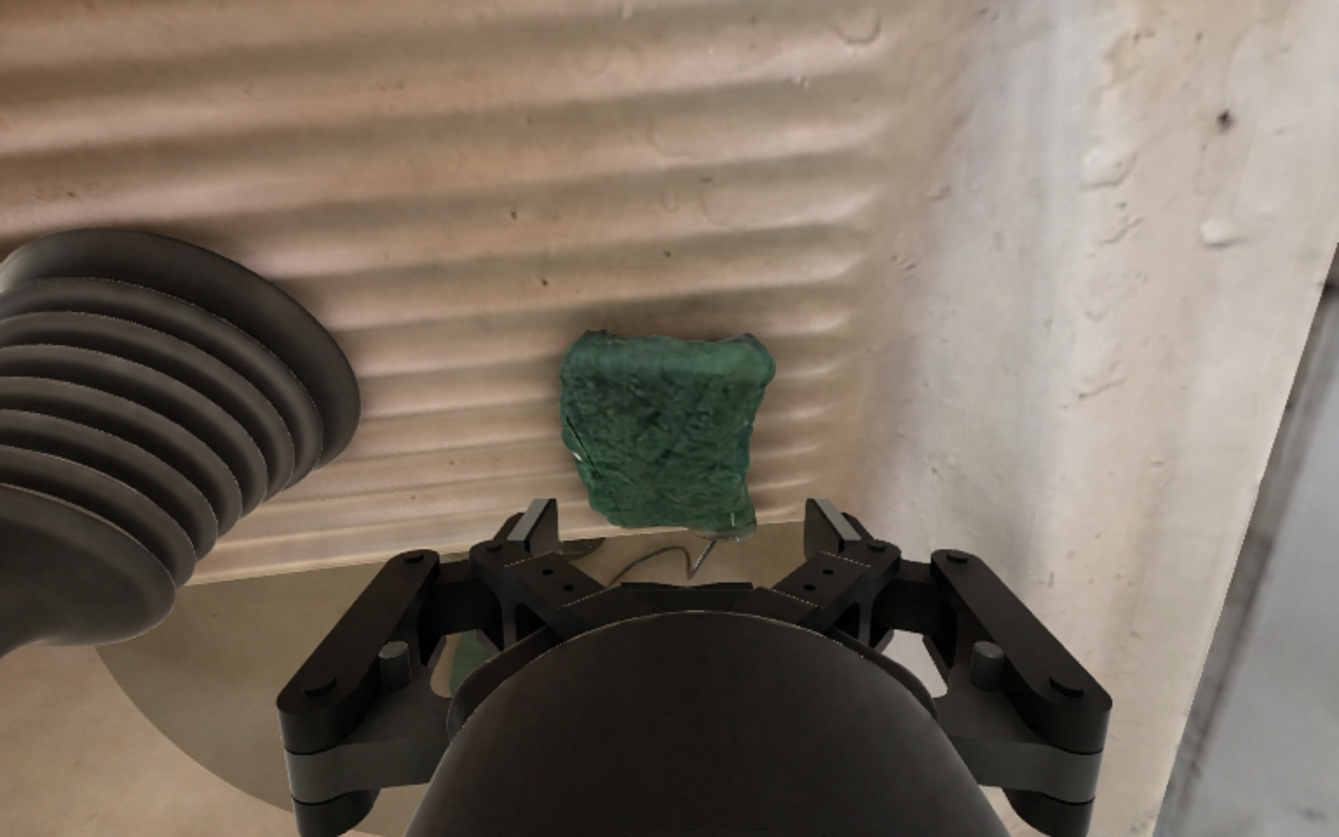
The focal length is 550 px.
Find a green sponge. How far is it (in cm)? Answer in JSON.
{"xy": [635, 438], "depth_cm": 21.5}
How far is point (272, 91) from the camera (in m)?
0.152
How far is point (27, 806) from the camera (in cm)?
27.7
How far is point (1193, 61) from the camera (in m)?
0.132
